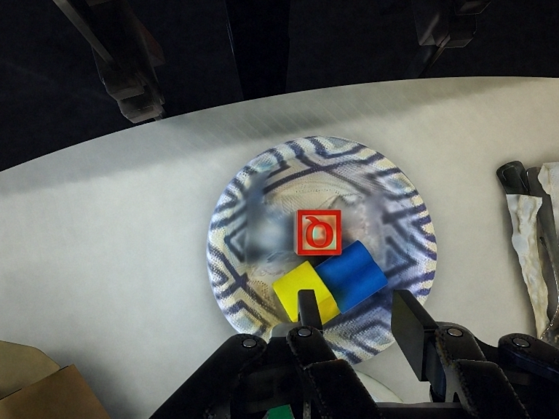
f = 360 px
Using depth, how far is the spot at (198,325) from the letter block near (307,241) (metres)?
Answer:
They're about 0.105 m apart.
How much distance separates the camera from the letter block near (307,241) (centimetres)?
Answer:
It's 23.6 cm away.
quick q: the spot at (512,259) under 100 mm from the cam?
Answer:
No.
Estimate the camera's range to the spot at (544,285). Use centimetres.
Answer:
The camera is 26.0 cm from the spot at (544,285).
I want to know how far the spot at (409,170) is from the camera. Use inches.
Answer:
Approximately 10.7 in.
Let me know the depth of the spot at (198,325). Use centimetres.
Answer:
Close to 26.2 cm.
